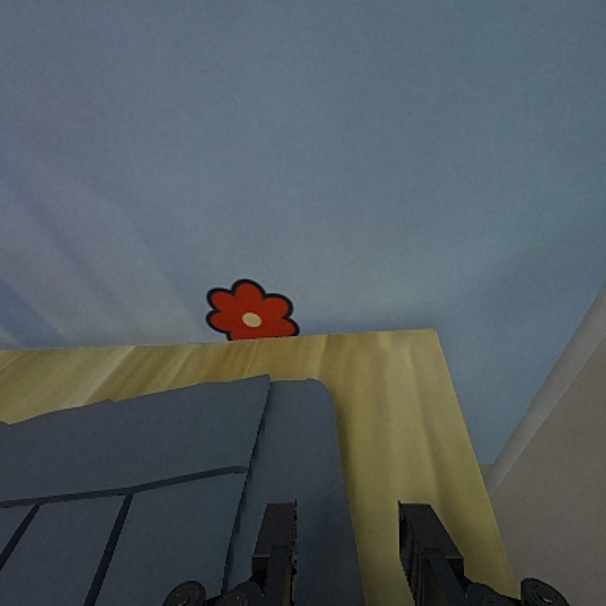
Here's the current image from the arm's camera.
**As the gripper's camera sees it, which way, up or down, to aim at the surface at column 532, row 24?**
up

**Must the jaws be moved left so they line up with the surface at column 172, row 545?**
yep

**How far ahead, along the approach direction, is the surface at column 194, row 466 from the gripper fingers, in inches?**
approximately 1.5 inches

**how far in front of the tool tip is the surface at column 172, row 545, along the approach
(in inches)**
approximately 0.7 inches

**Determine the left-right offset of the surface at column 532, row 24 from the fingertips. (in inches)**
right: 2.9 inches

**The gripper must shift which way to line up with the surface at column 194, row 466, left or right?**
left

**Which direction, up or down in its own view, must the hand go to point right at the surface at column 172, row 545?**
down

